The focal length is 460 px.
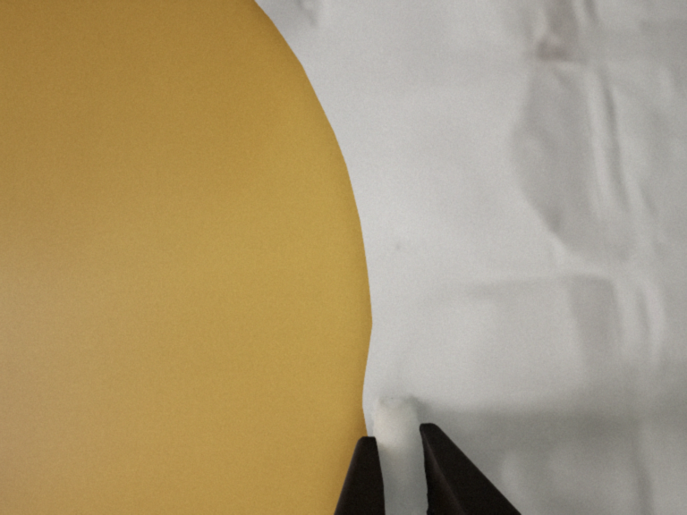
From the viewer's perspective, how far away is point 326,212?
0.100 metres

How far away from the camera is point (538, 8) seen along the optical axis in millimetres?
98

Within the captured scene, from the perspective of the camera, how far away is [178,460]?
0.314 feet

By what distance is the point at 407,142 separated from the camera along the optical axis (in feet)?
0.320

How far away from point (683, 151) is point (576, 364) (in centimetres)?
5.0

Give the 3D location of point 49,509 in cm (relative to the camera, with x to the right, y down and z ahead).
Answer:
(-6.0, 5.2, 9.5)

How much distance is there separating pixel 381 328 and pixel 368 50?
0.195 ft

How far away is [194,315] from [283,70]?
5.7 centimetres

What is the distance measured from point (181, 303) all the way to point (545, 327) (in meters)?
0.076

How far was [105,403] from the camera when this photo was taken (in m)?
0.096

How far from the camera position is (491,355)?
0.306ft

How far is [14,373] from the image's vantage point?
96 mm

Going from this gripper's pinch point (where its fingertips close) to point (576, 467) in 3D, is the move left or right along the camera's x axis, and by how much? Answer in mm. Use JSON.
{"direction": "right", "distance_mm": 36}

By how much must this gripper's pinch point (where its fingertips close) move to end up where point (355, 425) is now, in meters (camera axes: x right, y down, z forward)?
(-0.008, -0.004, 0.005)

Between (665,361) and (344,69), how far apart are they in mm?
90

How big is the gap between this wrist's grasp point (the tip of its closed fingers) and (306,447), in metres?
0.019

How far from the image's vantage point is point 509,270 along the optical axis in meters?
0.095

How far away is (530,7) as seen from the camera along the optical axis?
9.8cm

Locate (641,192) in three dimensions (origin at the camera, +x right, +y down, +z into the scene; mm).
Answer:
(62, -13, 95)

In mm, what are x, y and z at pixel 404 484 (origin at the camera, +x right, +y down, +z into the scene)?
(10, 39, 78)

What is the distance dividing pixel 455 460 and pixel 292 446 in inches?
1.51
